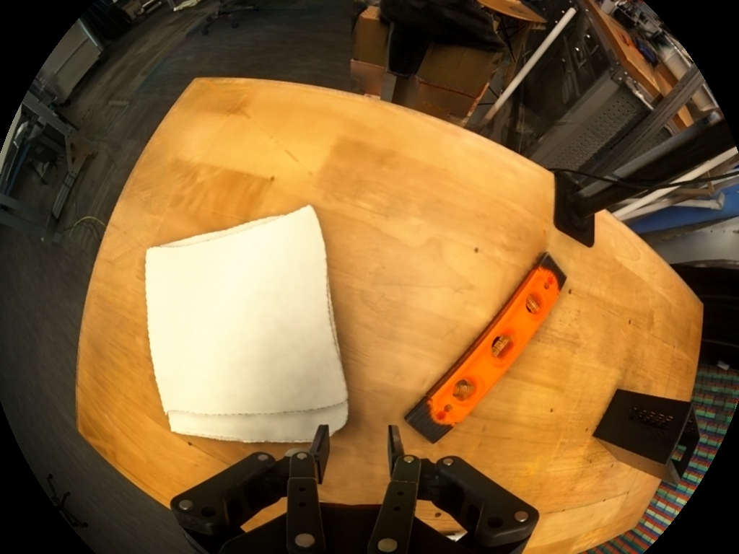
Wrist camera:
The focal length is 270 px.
nearest pick (the surface at [298, 125], the white cloth near [264, 361]) - The white cloth near [264, 361].
nearest pick (the surface at [225, 110], the surface at [491, 374]) - The surface at [491, 374].
true distance the surface at [471, 273] to the black box near [618, 431] - 30.4 centimetres.
the black box near [618, 431] z distance from camera - 19.6 centimetres.
